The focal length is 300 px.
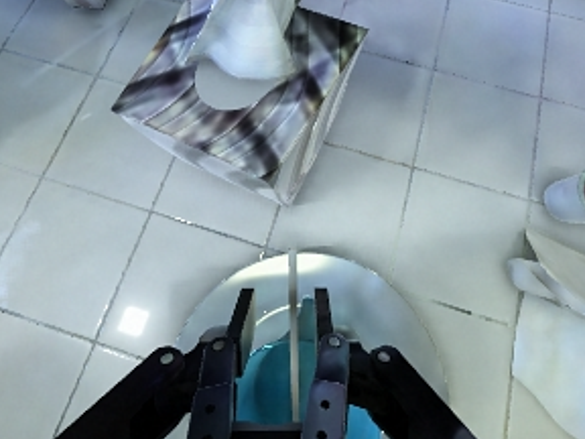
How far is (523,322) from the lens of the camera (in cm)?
26.8

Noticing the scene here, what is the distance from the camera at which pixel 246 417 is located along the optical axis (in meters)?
0.247

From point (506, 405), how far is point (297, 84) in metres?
0.298

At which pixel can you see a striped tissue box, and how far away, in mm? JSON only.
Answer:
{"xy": [230, 131], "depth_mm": 153}

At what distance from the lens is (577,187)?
22.6 centimetres

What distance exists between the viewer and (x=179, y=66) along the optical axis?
157 mm

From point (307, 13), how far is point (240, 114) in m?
0.076

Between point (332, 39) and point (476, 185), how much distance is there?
20.7 centimetres

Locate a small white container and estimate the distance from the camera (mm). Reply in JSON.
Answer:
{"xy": [575, 196], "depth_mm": 231}

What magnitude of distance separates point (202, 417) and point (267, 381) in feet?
0.552

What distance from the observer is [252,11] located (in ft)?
0.380

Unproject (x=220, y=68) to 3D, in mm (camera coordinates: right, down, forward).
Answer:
(-40, -89, 155)

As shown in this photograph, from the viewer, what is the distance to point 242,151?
15.3 centimetres

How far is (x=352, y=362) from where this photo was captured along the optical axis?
0.134 metres

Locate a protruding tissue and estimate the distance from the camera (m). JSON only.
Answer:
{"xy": [258, 7], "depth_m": 0.114}

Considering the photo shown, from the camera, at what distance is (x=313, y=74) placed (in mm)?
152

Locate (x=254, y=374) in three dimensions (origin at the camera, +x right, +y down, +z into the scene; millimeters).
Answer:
(-26, 106, 261)
